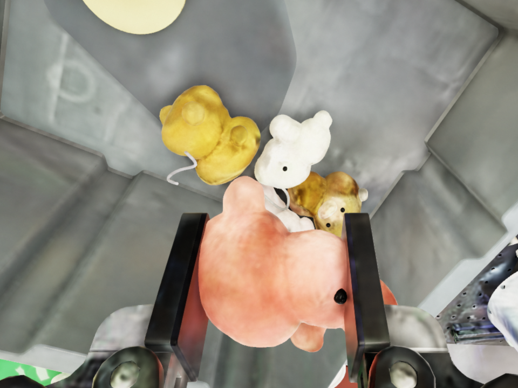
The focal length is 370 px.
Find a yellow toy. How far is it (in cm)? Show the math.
Pixel: (218, 133)
Endpoints: (205, 85), (216, 185)
Size in pixels = sqrt((216 - 205)^2 + (185 - 85)^2) = 101 px
Actual size: about 7.0 cm
Depth = focal length * actual size / size in pixels = 370 * 7.0 / 101 = 25.6 cm
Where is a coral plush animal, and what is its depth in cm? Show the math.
Pixel: (240, 274)
Endpoints: (199, 257), (346, 270)
Size in pixels = sqrt((346 - 199)^2 + (270 - 257)^2) = 148 px
Actual size: about 3.6 cm
Depth = focal length * actual size / size in pixels = 370 * 3.6 / 148 = 9.0 cm
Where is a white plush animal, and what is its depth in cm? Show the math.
Pixel: (297, 159)
Endpoints: (265, 146), (313, 164)
Size in pixels = sqrt((313 - 265)^2 + (164 - 146)^2) = 51 px
Actual size: about 3.8 cm
Depth = focal length * actual size / size in pixels = 370 * 3.8 / 51 = 27.6 cm
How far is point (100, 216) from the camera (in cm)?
26.2
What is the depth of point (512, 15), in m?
0.220
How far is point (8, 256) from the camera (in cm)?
19.9
